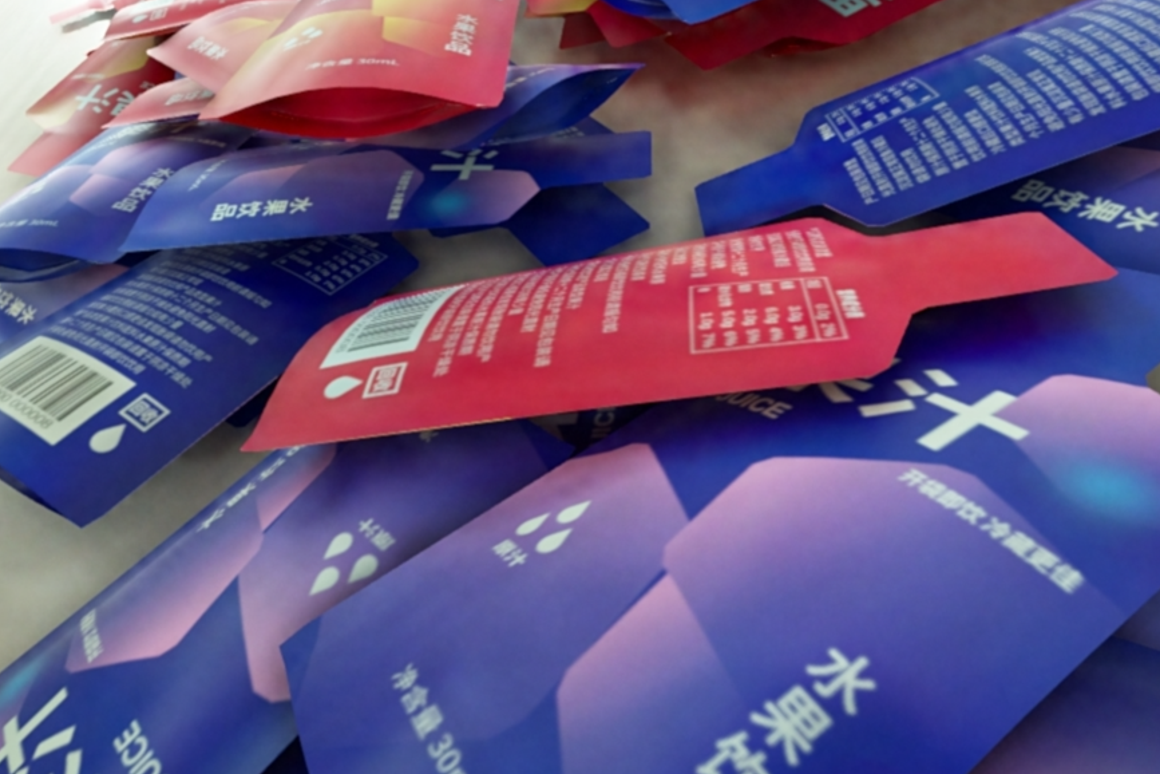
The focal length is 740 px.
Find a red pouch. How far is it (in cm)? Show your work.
Location: (661, 326)
Edges: (289, 364), (1107, 264)
Span in pixels = sqrt((1107 - 289)^2 + (364 - 264)^2) = 824 px
Physical span ≈ 13.4 cm
Distance = focal length * physical span / span in pixels = 740 * 13.4 / 824 = 12.0 cm
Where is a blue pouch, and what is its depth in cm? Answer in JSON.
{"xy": [949, 143], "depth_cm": 15.6}
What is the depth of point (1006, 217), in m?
0.127
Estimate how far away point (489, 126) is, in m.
0.164
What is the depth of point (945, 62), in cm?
18.4
